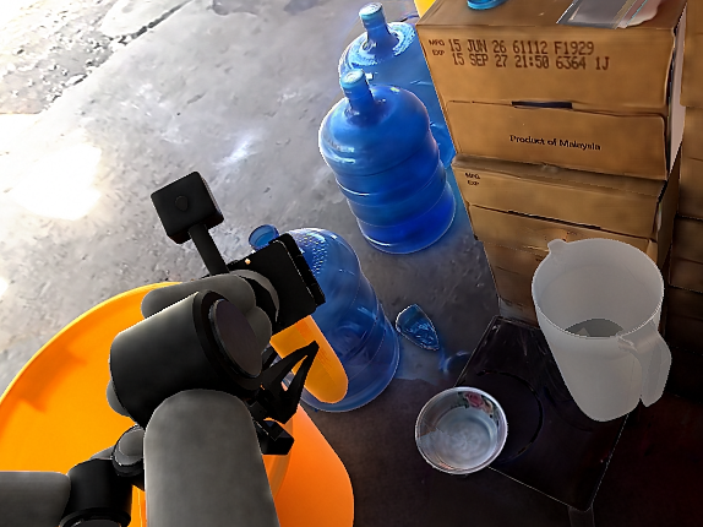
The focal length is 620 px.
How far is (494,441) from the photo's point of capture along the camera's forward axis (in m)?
1.009

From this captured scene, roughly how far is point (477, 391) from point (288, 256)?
63.2 cm

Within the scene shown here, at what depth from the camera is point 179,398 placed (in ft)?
1.008

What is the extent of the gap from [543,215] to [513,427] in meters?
0.363

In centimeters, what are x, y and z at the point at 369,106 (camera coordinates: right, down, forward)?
(4.0, -34.6, 136.3)

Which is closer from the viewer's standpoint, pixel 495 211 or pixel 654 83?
pixel 654 83

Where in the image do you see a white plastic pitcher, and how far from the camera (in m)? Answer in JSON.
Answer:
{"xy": [590, 313], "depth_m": 0.996}

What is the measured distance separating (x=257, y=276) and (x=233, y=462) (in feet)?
0.688

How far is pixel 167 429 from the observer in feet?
0.972

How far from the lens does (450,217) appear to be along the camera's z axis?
1.579 meters

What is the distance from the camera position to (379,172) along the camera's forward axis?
1378 millimetres

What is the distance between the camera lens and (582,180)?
832 mm

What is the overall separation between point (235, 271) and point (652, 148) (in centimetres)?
55.7

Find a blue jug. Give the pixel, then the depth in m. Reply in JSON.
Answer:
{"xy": [385, 183], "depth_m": 1.409}

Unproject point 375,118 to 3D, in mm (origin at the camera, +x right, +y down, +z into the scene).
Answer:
(53, -317, 1354)

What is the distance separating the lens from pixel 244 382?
0.327m

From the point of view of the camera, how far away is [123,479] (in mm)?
641

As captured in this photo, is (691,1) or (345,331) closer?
(691,1)
